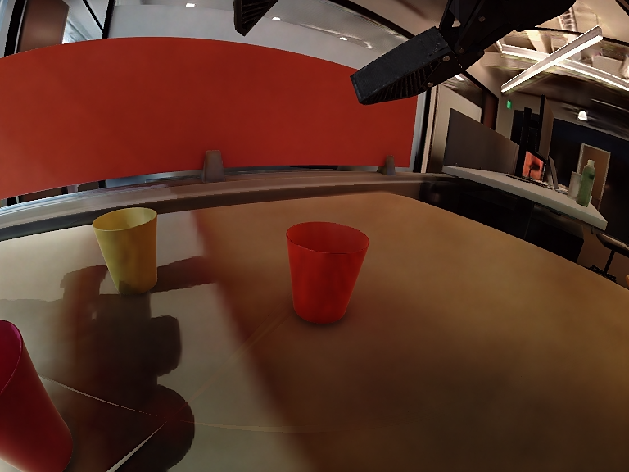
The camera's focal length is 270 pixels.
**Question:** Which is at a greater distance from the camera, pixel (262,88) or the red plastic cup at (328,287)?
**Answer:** pixel (262,88)

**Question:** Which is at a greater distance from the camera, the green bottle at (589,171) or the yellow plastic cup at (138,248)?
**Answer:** the green bottle

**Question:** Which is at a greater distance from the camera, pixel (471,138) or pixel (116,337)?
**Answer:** pixel (471,138)

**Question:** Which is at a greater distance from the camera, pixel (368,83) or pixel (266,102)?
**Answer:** pixel (266,102)

